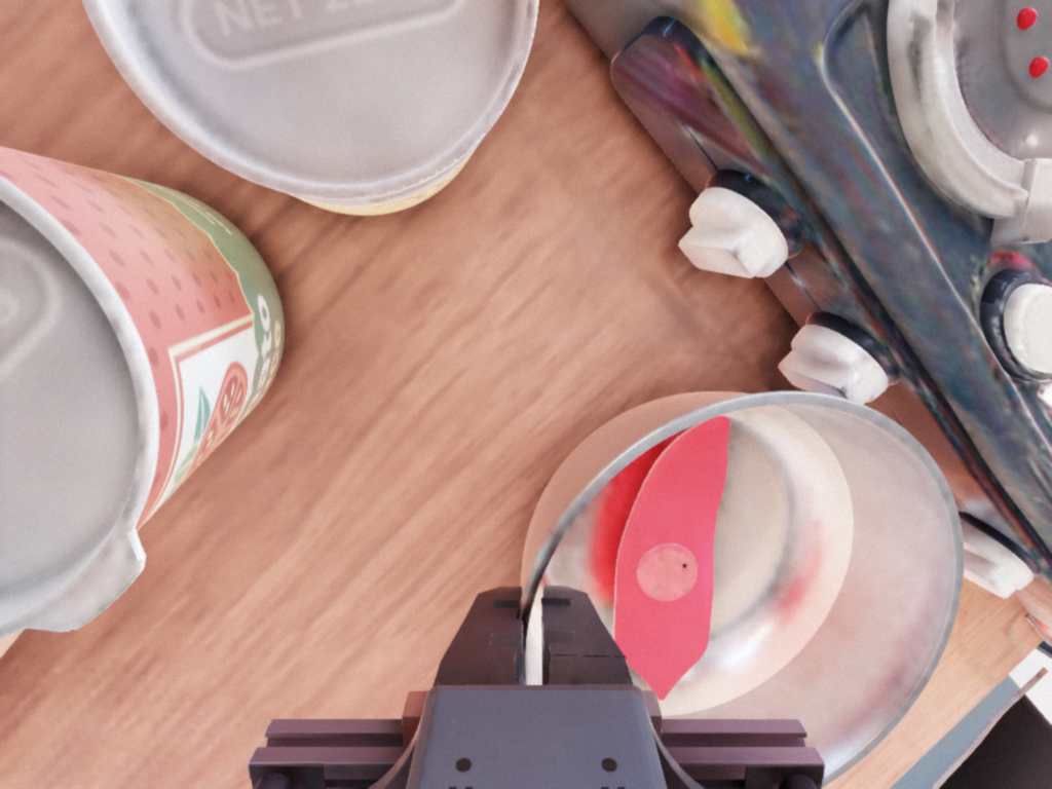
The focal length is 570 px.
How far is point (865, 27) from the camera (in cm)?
11.8
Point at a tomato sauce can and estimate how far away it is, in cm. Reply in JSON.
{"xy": [214, 266], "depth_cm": 10.5}
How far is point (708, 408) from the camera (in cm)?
12.3
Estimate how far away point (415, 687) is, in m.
0.182
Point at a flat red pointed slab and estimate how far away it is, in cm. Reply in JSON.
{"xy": [652, 569], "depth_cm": 16.8}
